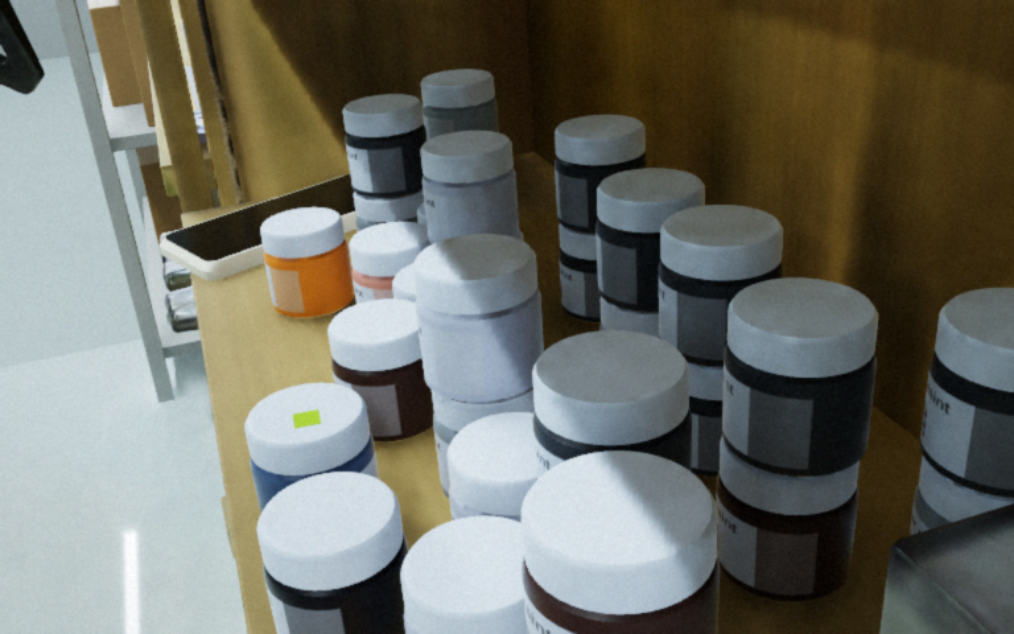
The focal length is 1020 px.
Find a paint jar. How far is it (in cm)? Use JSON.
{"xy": [795, 418], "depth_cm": 31.9}
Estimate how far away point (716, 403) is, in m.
0.404
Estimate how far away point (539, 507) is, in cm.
24.2
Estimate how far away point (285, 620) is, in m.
0.330
